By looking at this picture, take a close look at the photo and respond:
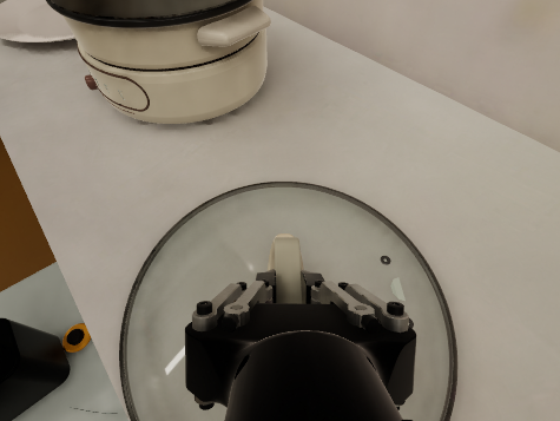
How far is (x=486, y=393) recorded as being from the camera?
241 mm

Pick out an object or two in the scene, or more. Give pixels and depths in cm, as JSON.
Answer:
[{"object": "cream electric pot", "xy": [136, 64], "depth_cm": 34.9}]

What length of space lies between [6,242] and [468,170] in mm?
1574

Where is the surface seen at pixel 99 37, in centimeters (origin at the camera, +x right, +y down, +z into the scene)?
(-21.4, -20.5, 33.0)

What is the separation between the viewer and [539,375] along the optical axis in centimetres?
25.0

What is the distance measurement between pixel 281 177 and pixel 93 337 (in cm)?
26.6

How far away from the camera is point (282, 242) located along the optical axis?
0.722ft

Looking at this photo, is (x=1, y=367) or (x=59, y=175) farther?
(x=1, y=367)

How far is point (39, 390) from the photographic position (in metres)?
0.60

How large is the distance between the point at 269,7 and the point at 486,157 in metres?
0.61

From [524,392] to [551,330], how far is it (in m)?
0.07

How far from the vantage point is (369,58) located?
1.897ft

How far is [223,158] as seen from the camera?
393mm

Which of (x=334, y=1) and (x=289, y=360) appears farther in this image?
(x=334, y=1)

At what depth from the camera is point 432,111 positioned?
18.18 inches

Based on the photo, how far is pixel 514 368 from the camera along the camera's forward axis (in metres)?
0.25

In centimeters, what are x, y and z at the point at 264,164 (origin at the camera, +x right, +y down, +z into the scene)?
(-2.2, -6.3, 38.8)

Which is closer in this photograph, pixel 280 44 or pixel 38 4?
pixel 280 44
